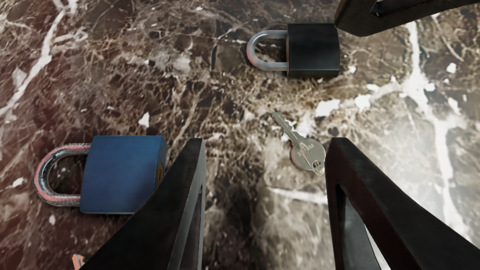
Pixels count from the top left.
(1) Looking at the image, how far left or right of the fingertips is the blue padlock at pixel (121, 175)?
Solution: left by 63 millimetres
(2) Which one is less far from the gripper tips: the key at pixel (302, 151) or the black padlock at pixel (306, 41)?
Solution: the key
(3) Please check if the fingers are aligned to the surface at (138, 101) within 50 millimetres. Reply YES or NO.
Solution: NO
(4) Left/right offset of the surface at (336, 69) with respect to the end effector?
Solution: right by 43 millimetres
